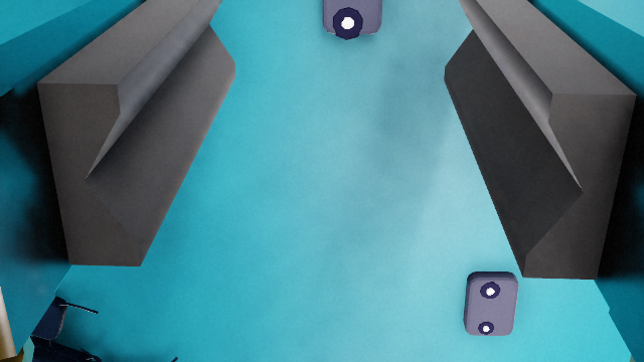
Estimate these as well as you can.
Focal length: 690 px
Quick one: depth of point (467, 182)? Answer in cm. Round it. Number only.
Answer:
17
is point (229, 133) nearer to camera compared to point (148, 130)
Answer:
No
Tell me the distance between the camera and point (228, 18). Answer in cm. Round it. Number only.
Answer:
15
Give me the direct distance from point (229, 133) to point (467, 182). Answer in cm. Round it. Number only.
Answer:
6
Estimate the camera's range to point (524, 166). Answer in cm. Round it. Number only.
Answer:
8
Looking at this photo, would you say point (615, 67) is nearer to the camera than point (242, 170)?
Answer:
Yes
